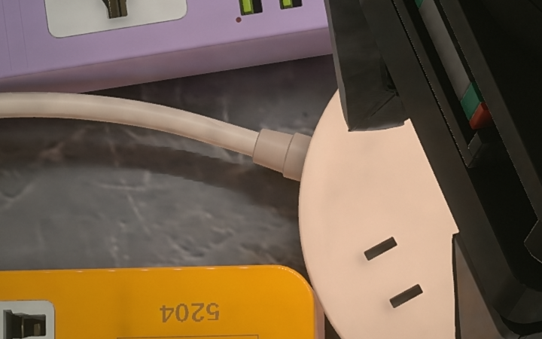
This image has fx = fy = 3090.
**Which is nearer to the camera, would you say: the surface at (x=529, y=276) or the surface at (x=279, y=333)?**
the surface at (x=529, y=276)

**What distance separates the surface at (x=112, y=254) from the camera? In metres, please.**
around 0.763 metres

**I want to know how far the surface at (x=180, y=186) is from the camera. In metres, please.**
around 0.764 metres

